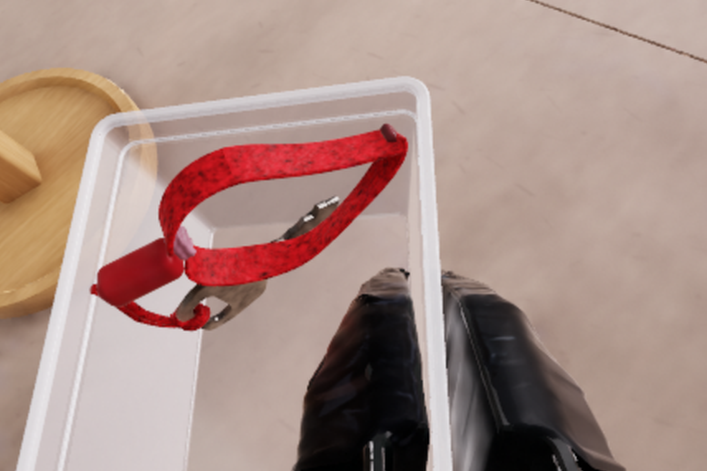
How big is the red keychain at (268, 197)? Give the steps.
Actual size: about 6.2 cm
Edges: (119, 310), (351, 135)
Size in the image = sqrt((351 - 119)^2 + (310 - 135)^2) = 291 px
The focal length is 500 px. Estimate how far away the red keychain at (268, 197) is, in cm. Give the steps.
Depth = focal length * actual size / size in the image = 500 * 6.2 / 291 = 10.7 cm
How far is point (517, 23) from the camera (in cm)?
22.7
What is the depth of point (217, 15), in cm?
26.4
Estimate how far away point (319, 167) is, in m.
0.09
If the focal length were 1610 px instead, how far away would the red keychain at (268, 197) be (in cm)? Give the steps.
Depth = focal length * actual size / size in the image = 1610 * 6.2 / 291 = 34.3 cm
